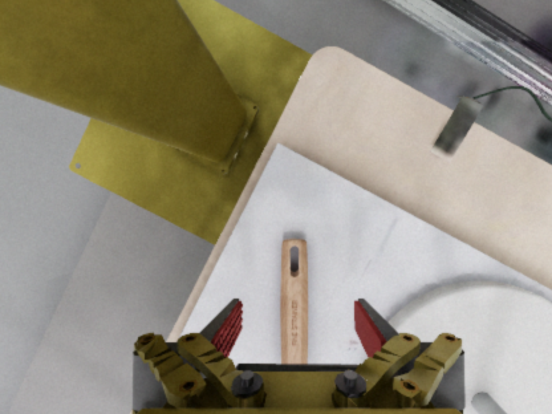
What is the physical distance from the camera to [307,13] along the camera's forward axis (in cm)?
77.8

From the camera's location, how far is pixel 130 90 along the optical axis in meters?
0.24

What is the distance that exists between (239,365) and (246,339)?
12.7 cm

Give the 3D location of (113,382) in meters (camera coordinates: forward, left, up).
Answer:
(0.943, 0.597, -0.658)

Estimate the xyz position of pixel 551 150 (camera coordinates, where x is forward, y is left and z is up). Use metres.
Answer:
(0.717, -0.972, 0.200)

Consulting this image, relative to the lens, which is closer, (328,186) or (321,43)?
(328,186)

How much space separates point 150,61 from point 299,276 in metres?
0.25

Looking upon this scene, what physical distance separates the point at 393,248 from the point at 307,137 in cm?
12.7

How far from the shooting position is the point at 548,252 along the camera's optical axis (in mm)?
197

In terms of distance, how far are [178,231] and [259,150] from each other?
1.632 feet

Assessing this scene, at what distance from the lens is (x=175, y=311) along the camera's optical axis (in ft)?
2.95

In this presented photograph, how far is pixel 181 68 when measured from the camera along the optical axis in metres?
0.28

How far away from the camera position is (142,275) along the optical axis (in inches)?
35.50

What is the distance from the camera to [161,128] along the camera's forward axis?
0.989 ft

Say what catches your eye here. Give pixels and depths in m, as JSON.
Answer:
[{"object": "small mesh strainer", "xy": [288, 289], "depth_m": 0.190}]

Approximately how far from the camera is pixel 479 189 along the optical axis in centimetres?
20.0

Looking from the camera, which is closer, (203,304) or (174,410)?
(174,410)

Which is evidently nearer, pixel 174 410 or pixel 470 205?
pixel 174 410
